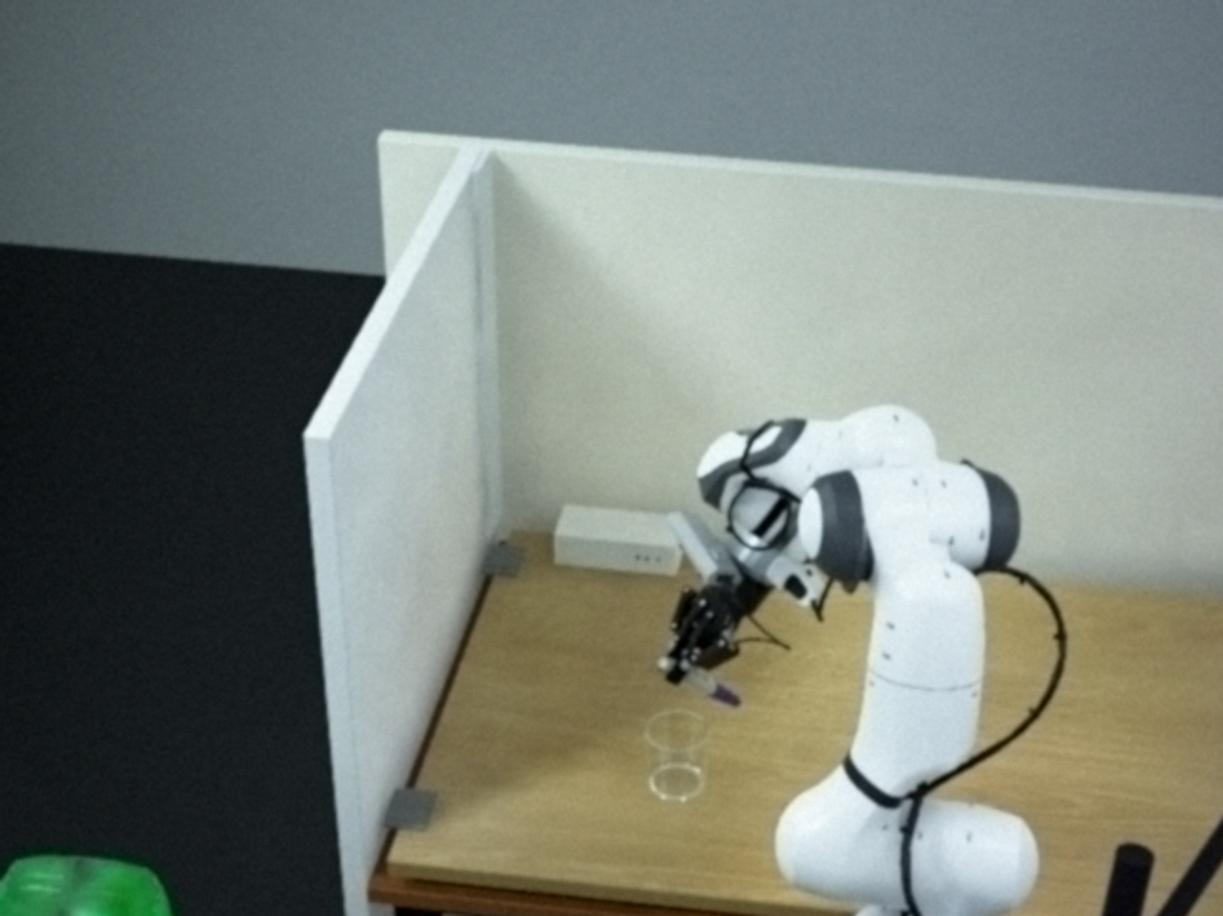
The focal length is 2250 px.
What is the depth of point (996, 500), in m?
2.171
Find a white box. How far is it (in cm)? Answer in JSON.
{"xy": [615, 552], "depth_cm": 322.8}
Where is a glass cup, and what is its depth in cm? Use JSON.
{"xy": [670, 737], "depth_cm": 285.8}
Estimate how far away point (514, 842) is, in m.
2.755
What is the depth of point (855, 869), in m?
2.171
